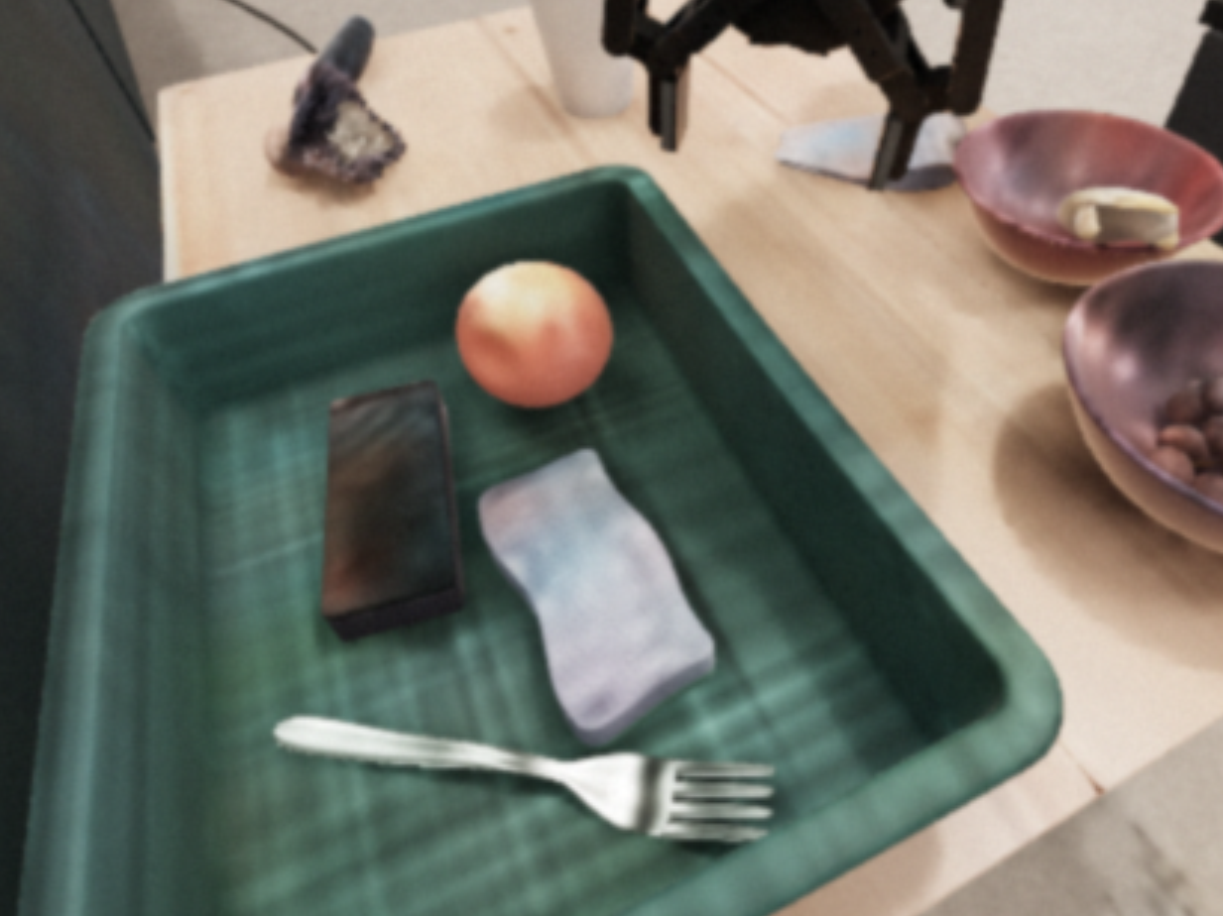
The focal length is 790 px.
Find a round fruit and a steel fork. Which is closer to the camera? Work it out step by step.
Round fruit: at (519, 355), depth ~ 35.7 cm
Steel fork: at (623, 801), depth ~ 27.2 cm
Depths: 27.2 < 35.7
Closer: steel fork
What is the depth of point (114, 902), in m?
0.209
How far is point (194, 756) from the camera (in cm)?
27.6
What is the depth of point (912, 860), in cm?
26.1
